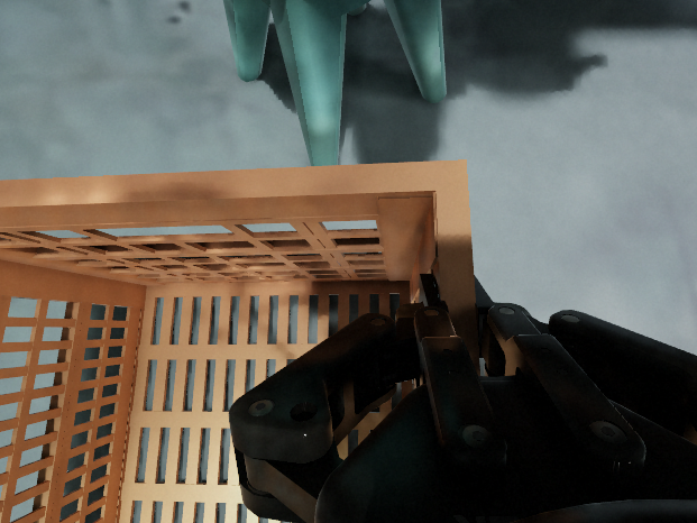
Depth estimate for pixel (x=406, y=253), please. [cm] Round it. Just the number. 26
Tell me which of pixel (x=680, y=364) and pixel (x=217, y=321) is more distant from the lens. pixel (x=217, y=321)
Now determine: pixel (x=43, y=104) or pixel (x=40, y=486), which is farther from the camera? pixel (x=43, y=104)
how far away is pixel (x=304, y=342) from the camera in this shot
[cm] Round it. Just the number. 41
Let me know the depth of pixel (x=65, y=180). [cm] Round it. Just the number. 17
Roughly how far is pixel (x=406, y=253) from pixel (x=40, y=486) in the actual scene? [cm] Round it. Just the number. 35
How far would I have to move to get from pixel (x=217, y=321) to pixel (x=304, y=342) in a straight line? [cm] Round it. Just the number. 11
